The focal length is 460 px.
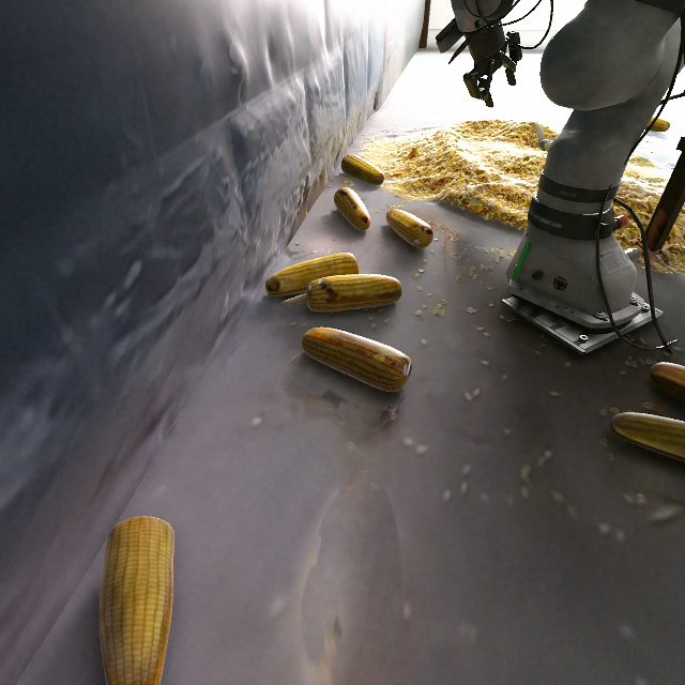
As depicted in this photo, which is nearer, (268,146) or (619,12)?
(619,12)

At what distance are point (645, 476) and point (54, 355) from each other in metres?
0.621

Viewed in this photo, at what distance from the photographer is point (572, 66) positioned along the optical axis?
537 millimetres

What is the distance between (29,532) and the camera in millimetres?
374

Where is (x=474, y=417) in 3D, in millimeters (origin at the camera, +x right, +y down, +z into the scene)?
(173, 99, 597)

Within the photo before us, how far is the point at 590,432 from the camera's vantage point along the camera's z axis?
0.576 m

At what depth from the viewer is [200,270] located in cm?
58.7

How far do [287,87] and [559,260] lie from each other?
22.61 inches

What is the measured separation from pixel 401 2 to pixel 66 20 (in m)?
2.416

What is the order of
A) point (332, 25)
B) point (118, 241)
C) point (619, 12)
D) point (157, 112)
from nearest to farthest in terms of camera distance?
point (118, 241) → point (157, 112) → point (619, 12) → point (332, 25)

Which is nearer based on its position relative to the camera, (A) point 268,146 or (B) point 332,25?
(A) point 268,146

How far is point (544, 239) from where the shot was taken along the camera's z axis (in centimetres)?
72.3

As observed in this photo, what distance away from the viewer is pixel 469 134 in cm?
148.0

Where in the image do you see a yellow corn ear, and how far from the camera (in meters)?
[149,598], 0.377 meters

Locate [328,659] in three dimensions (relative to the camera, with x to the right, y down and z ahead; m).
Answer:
(-0.012, 0.268, 0.386)

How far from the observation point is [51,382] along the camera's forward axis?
37.2 centimetres

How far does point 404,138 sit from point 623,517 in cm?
148.9

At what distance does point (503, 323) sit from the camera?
762 mm
